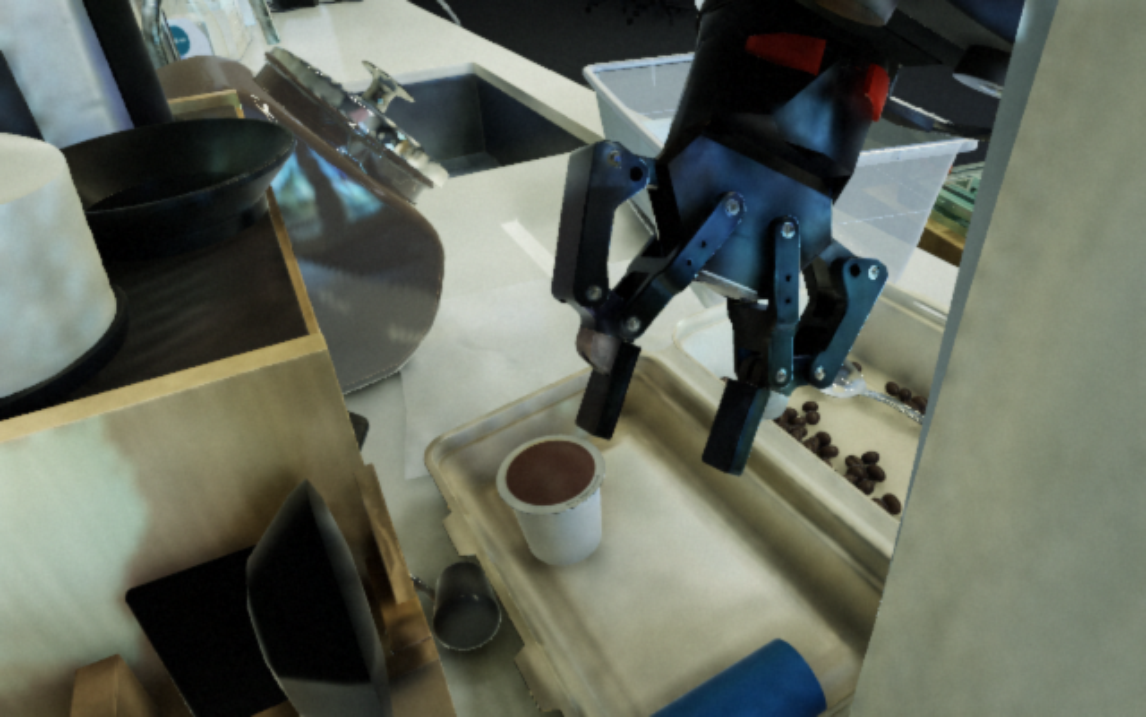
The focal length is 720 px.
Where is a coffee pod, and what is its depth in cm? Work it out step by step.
Pixel: (575, 472)
Edges: (550, 436), (550, 564)
Apparent size = 564 - 436 = 128 px
Actual size ≈ 6.0 cm
Depth = focal length * actual size / apparent size = 720 * 6.0 / 128 = 33.8 cm
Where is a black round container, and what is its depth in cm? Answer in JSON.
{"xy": [124, 198], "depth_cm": 22.9}
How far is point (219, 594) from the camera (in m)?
0.160
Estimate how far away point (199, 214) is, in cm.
19.2
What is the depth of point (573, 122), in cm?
95.2
